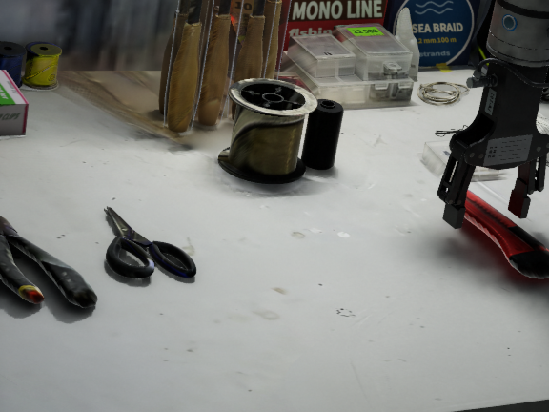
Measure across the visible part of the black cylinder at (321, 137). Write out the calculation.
Actual size ≈ 6.1 cm
Edge pixels: (315, 169), (328, 100)
Size in pixels = √((328 − 315)² + (169 − 100)²) = 70 px
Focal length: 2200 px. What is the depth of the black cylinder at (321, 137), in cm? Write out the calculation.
Depth = focal length × actual size ÷ size in pixels = 2200 × 6.1 ÷ 70 = 191.7 cm
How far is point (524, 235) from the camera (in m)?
1.795
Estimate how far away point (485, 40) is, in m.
2.142
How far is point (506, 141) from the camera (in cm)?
179.5
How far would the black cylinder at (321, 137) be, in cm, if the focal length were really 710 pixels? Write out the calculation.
Depth = focal length × actual size ÷ size in pixels = 710 × 6.1 ÷ 70 = 61.9 cm
